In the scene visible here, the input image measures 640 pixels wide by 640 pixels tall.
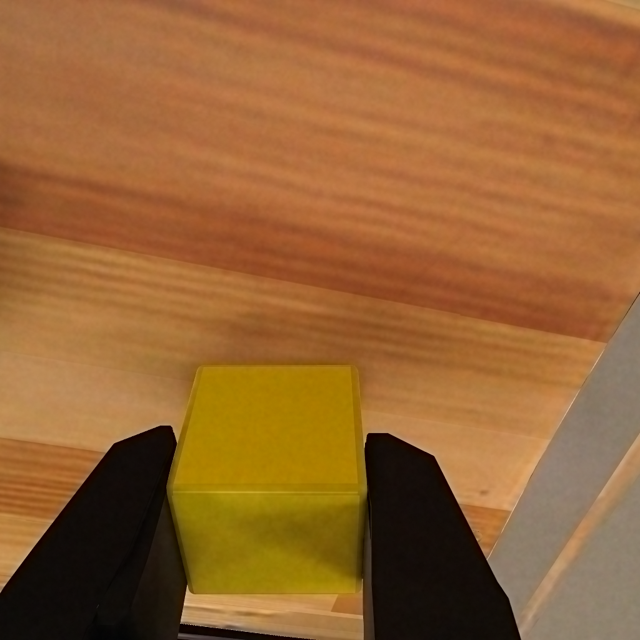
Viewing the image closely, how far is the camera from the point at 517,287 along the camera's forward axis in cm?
12.3

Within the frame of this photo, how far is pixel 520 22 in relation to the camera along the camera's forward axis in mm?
94

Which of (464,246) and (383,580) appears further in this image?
(464,246)

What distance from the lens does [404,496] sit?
0.282 feet

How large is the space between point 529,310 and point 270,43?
0.075 meters

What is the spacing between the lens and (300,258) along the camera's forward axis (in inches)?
4.65

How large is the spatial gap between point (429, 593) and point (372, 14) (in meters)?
0.086

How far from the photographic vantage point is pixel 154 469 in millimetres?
87

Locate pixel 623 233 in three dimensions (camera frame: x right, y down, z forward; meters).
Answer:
(0.060, -0.017, 0.116)

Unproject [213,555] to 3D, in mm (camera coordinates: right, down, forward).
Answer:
(-17, 38, 94)

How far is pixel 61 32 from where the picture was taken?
3.71 inches

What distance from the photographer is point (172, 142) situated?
104 millimetres

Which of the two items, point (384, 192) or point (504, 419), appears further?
point (504, 419)

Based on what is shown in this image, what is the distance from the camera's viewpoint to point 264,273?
4.72 inches

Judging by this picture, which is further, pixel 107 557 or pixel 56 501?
pixel 56 501

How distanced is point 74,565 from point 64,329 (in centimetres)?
6.6

